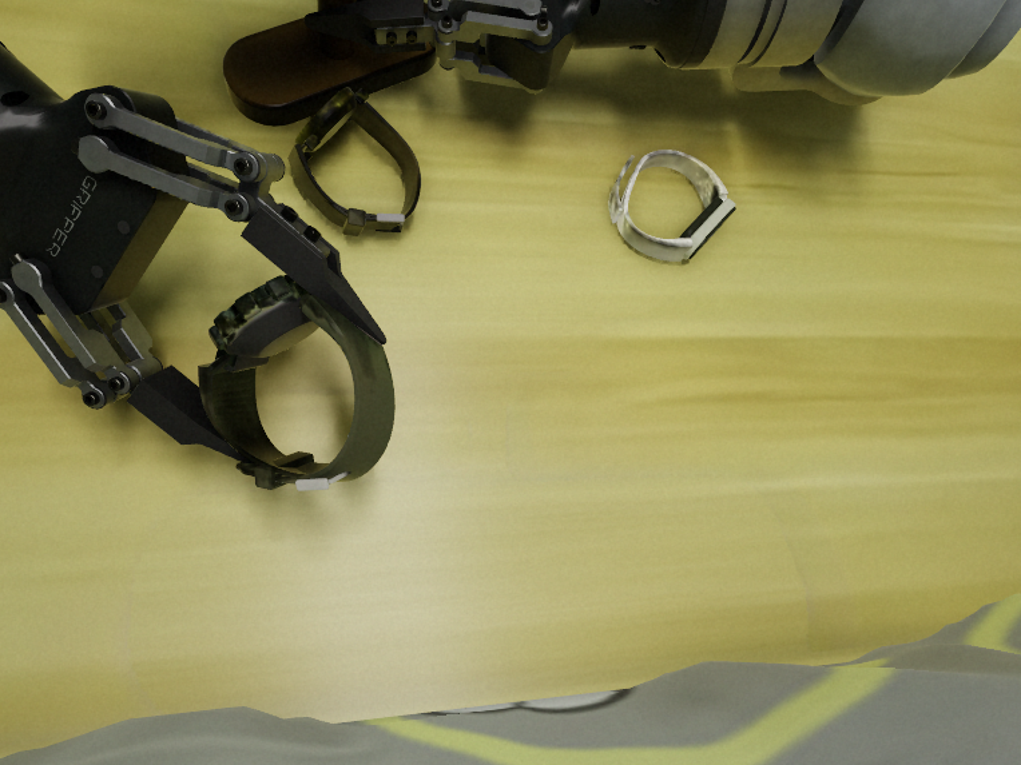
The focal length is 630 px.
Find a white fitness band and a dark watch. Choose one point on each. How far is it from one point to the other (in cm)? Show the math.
White fitness band: at (714, 191), depth: about 37.0 cm
Dark watch: at (249, 327), depth: about 22.2 cm
Gap in the image plane: about 24.4 cm
Depth gap = 37.0 - 22.2 = 14.8 cm
Straight-line distance = sqrt(gap in the image plane^2 + depth gap^2) = sqrt(24.4^2 + 14.8^2) = 28.5 cm
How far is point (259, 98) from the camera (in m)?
0.327
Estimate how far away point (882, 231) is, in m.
0.406
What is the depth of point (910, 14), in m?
0.288
